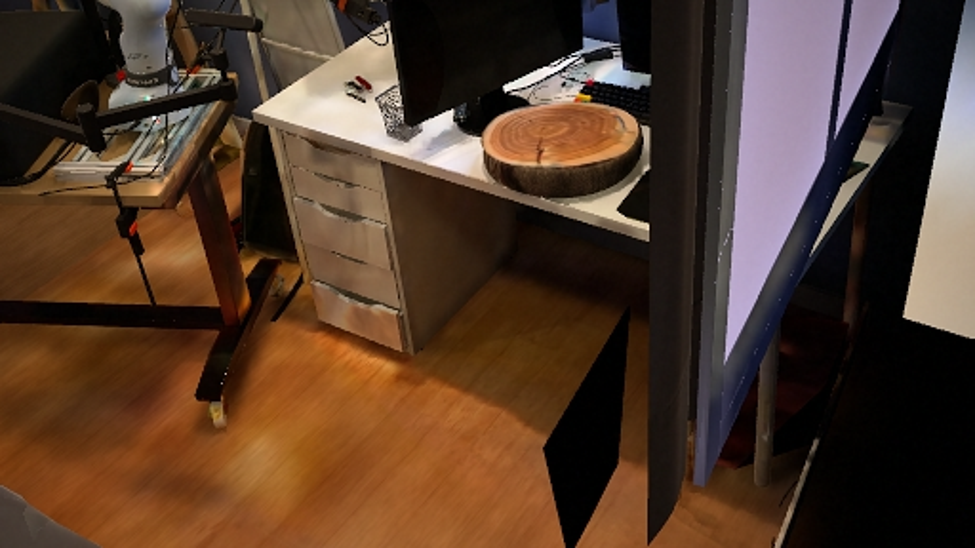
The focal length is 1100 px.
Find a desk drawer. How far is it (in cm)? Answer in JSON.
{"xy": [345, 160], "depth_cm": 289.6}
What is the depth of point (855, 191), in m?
2.45
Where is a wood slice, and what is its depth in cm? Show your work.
Location: (595, 145)
Opposite edges: (483, 149), (643, 149)
Size in pixels = 643 - 483 = 160 px
Actual size ≈ 37.2 cm
Distance from the camera = focal length · actual size / size in pixels = 1100 · 37.2 / 160 = 255.8 cm
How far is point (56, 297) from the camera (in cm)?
361.9
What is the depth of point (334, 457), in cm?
295.1
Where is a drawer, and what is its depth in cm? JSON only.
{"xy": [360, 280], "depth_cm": 315.1}
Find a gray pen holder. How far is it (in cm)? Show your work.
Location: (400, 134)
Opposite edges: (382, 93), (409, 139)
Size in pixels = √((409 - 382)² + (139 - 93)²) = 53 px
Actual size ≈ 13.5 cm
Distance from the camera = focal length · actual size / size in pixels = 1100 · 13.5 / 53 = 280.2 cm
